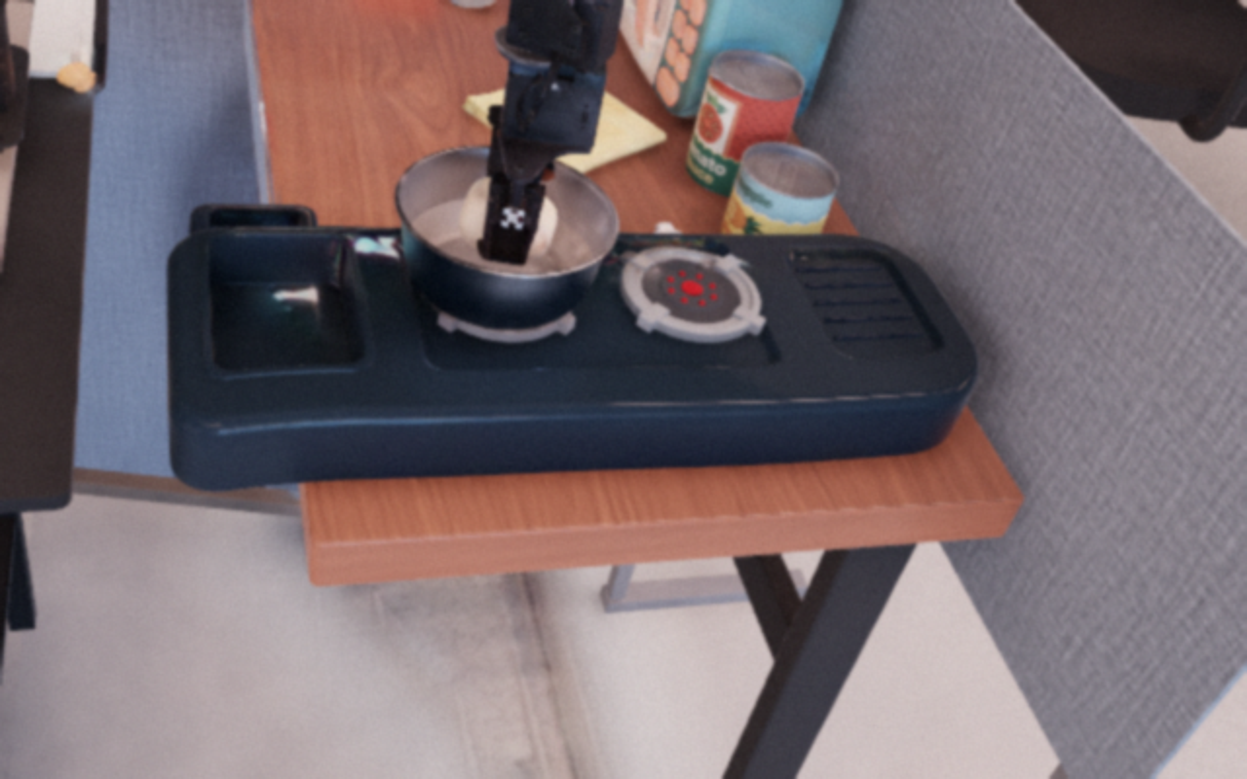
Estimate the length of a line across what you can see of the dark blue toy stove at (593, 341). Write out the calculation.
Real span ≈ 44.5 cm
Edge pixels: (167, 348), (970, 336)
Span in the image = √((970 - 167)² + (348 - 336)²) = 803 px
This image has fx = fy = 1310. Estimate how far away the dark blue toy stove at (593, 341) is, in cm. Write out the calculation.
Distance = focal length · real span / span in the image = 1310 · 44.5 / 803 = 72.6 cm
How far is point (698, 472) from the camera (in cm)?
70.8
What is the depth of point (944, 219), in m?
0.833
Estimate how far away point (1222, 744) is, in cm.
158.5
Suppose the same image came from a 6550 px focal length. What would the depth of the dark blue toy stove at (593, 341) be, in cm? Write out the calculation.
Distance = focal length · real span / span in the image = 6550 · 44.5 / 803 = 363.0 cm
